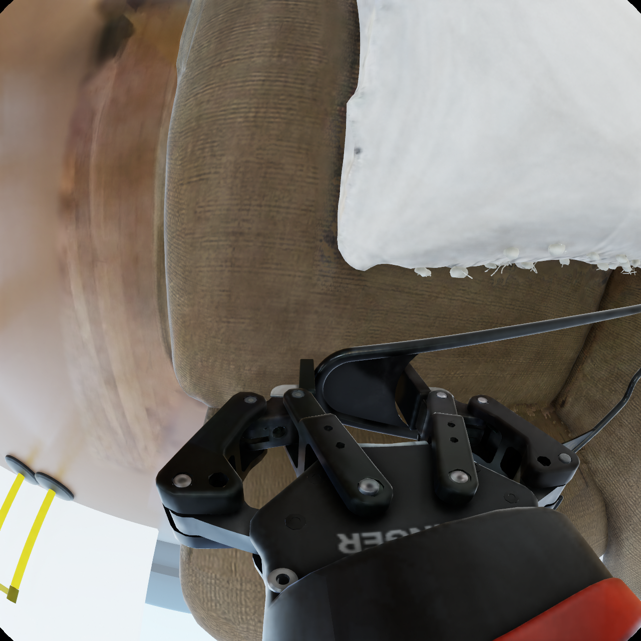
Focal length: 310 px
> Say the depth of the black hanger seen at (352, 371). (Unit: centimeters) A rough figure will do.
15 centimeters.
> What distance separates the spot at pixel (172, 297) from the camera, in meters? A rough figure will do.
0.28 meters.
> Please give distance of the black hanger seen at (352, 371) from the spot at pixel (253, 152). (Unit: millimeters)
168 millimeters.
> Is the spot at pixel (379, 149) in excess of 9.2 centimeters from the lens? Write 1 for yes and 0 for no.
1
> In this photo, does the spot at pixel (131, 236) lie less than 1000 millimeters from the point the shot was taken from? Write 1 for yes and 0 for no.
1
